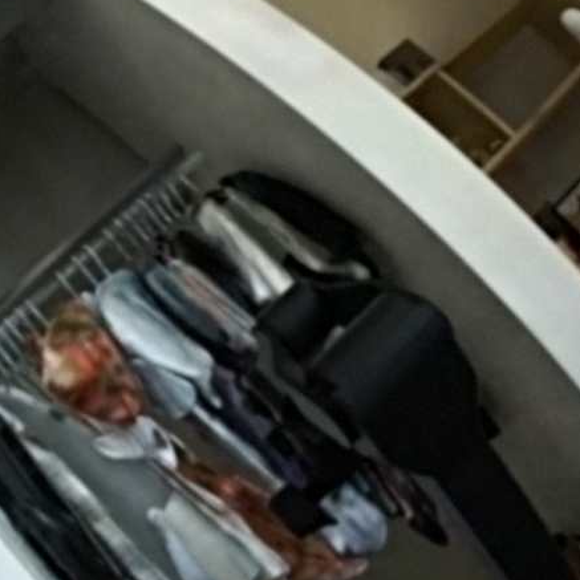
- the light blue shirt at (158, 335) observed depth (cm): 95
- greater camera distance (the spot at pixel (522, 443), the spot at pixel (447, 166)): spot at pixel (522, 443)
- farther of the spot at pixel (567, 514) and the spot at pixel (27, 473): spot at pixel (567, 514)
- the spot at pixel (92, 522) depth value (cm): 85
